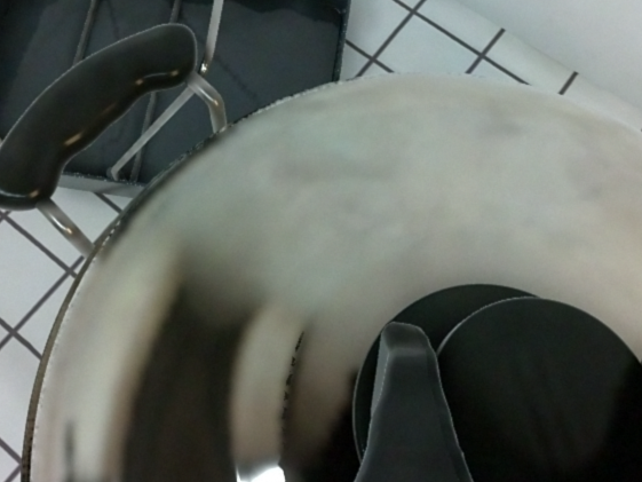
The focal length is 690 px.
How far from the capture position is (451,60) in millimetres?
391

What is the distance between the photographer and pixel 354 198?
0.159m

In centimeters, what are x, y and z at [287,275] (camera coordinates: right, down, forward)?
(-0.7, 0.7, 15.0)

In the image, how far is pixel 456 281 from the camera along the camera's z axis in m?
0.148

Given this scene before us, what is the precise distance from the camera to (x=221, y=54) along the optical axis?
0.381 metres

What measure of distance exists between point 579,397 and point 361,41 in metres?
0.313

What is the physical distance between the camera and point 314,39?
387 mm

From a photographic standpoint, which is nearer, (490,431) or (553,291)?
(490,431)

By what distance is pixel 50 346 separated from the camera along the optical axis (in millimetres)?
183

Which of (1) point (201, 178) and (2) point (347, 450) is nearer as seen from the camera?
(2) point (347, 450)

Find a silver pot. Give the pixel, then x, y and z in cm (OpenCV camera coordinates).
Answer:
(125, 69), at (-6.1, -5.3, 20.7)

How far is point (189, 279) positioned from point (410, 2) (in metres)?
0.301

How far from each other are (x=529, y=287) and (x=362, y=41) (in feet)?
0.900

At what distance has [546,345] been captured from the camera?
11.5cm

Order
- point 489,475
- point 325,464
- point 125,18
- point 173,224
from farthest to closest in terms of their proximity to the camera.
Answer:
point 125,18 > point 173,224 > point 325,464 > point 489,475

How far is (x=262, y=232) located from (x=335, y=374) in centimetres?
3.6

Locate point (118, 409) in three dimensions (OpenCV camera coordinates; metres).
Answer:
(-0.042, 0.035, 0.143)

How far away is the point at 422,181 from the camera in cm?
16.1
